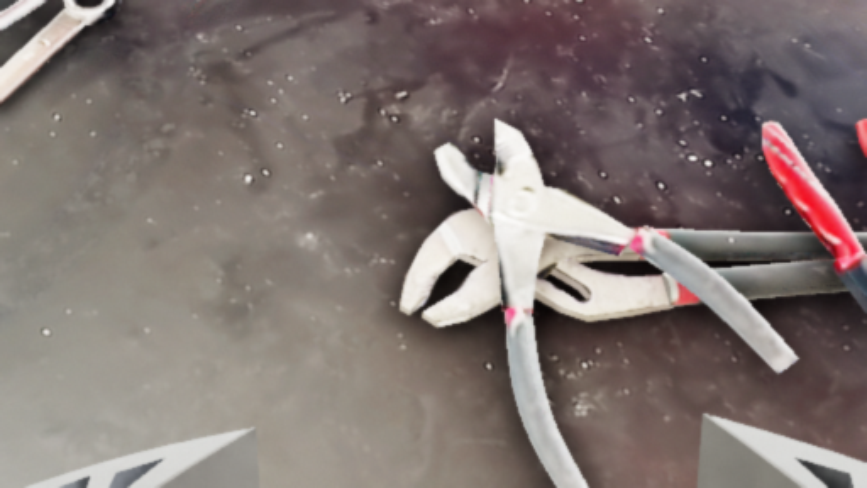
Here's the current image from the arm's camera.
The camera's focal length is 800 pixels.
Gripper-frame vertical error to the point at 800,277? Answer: 29 mm down
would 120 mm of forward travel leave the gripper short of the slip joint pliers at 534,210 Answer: Yes
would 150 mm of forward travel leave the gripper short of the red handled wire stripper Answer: Yes
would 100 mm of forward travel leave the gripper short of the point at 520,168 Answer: Yes
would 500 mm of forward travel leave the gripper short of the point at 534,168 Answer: No
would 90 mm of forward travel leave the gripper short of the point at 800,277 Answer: Yes
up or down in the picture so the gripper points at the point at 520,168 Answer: Up
